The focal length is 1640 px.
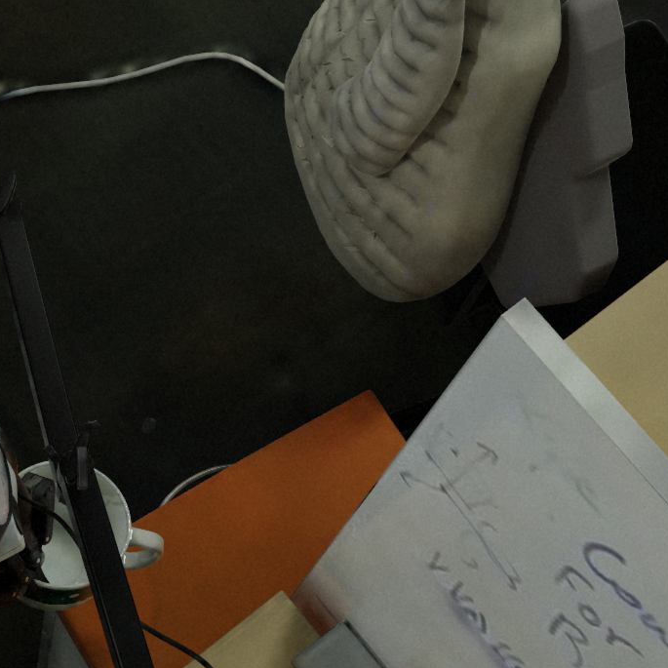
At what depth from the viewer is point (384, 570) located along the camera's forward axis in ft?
4.060

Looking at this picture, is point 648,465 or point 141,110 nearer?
point 648,465

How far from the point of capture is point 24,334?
1144 millimetres

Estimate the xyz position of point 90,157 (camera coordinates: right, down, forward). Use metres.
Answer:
(-0.361, -0.261, 2.421)

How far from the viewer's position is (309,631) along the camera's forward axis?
1.357 m

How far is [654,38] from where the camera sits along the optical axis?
2092 millimetres

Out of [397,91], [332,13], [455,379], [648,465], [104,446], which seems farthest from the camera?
[104,446]

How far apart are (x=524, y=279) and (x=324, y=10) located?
34.6 cm

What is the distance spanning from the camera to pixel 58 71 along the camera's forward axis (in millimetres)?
2468

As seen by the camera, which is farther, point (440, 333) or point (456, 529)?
point (440, 333)

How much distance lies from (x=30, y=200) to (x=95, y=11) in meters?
0.346

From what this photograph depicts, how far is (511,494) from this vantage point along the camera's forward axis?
100.6cm

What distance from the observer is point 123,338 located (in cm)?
231.7

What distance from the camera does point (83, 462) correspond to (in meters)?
1.062

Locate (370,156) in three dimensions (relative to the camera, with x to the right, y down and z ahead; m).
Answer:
(0.033, -0.164, 1.520)

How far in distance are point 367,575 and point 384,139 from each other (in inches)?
16.54

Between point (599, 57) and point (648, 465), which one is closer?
point (648, 465)

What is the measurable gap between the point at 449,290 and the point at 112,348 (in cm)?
61.2

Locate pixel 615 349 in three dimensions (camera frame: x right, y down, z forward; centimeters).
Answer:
(26.3, 1.5, 154.1)

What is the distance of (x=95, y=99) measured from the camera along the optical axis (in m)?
2.461

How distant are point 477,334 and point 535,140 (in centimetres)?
88.1

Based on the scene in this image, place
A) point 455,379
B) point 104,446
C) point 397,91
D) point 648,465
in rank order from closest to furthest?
1. point 648,465
2. point 455,379
3. point 397,91
4. point 104,446

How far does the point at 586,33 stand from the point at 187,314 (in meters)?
1.039
